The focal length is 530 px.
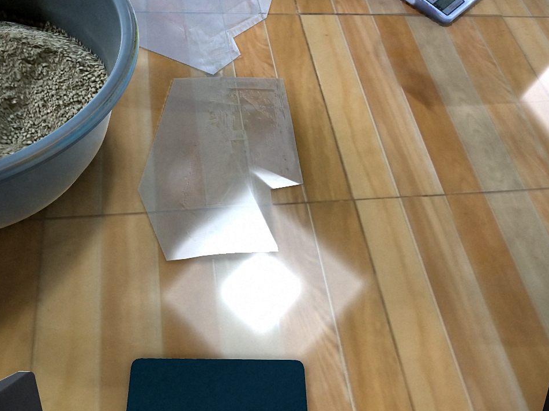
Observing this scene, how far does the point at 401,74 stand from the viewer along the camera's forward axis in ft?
2.863

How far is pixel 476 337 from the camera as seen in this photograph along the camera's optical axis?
0.629 m

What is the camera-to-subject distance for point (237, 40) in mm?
865

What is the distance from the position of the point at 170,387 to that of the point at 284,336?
13.4 centimetres

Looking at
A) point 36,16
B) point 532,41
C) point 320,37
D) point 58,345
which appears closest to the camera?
point 58,345

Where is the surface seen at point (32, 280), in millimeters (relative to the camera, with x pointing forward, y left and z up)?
(594, 270, -83)

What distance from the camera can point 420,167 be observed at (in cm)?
76.6

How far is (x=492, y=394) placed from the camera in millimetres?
593

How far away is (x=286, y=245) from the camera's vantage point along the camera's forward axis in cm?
66.4

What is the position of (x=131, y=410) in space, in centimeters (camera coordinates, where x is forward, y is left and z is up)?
(52.8, 14.2, -20.4)

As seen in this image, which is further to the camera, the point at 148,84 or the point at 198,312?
the point at 148,84

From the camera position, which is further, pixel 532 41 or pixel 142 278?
pixel 532 41

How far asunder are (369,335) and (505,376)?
161 millimetres

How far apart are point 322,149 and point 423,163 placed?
0.148m

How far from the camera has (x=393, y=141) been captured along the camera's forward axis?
787mm

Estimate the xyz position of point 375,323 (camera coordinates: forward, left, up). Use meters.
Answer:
(0.621, -0.118, -0.138)

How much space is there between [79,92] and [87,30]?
8.6 centimetres

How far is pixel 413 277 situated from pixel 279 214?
185 millimetres

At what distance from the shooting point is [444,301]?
0.650 meters

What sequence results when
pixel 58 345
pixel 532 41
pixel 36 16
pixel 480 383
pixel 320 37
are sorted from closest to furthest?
pixel 58 345, pixel 480 383, pixel 36 16, pixel 320 37, pixel 532 41

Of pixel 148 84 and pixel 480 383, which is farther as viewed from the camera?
pixel 148 84

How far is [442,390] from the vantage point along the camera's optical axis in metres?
0.587

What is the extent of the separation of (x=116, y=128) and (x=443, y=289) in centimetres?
48.0
